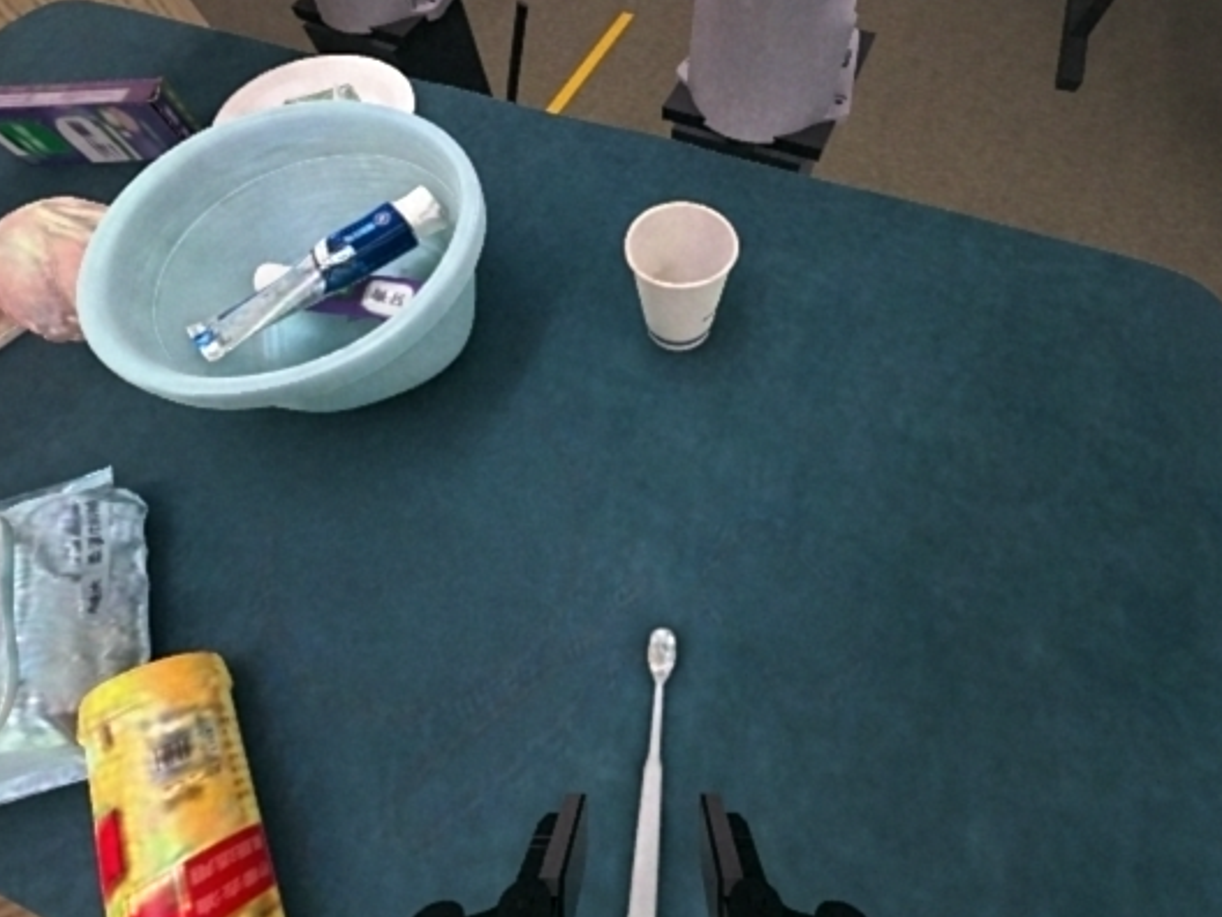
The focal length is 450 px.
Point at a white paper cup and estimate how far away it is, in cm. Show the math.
Position in the image: (686, 290)
Opposite edges: (625, 254), (721, 291)
Span in the image = sqrt((721 - 625)**2 + (291 - 254)**2) = 103 px
Physical span ~ 7.0 cm
Distance = focal length * physical span / span in the image = 450 * 7.0 / 103 = 30.6 cm
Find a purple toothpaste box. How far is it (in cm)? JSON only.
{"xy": [126, 109], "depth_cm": 42.7}
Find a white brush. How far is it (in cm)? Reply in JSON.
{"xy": [644, 915], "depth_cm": 23.6}
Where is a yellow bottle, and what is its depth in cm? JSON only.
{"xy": [151, 728], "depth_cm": 23.4}
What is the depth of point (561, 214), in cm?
42.9
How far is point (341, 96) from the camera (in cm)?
45.2
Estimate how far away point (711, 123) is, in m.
0.456
